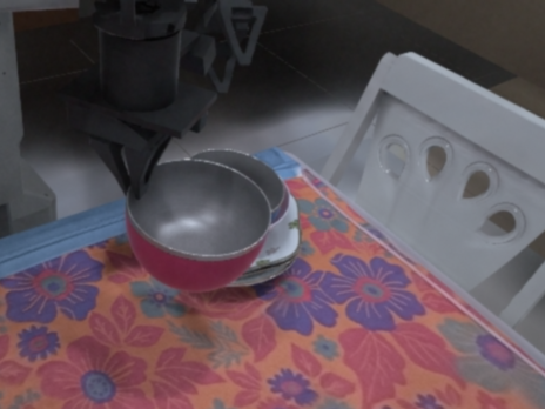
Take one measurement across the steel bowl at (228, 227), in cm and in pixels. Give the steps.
Actual size ≈ 12.2 cm
Edge pixels: (125, 220), (268, 232)
Apparent size = √((268 − 125)² + (232 − 220)²) = 144 px
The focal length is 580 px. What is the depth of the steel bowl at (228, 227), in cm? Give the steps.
Distance = focal length × actual size ÷ apparent size = 580 × 12.2 ÷ 144 = 49.1 cm
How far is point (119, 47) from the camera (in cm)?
38.7
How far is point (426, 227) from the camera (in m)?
0.881
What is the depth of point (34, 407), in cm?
55.0
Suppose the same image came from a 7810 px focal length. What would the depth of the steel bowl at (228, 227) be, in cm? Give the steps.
Distance = focal length × actual size ÷ apparent size = 7810 × 12.2 ÷ 144 = 661.7 cm
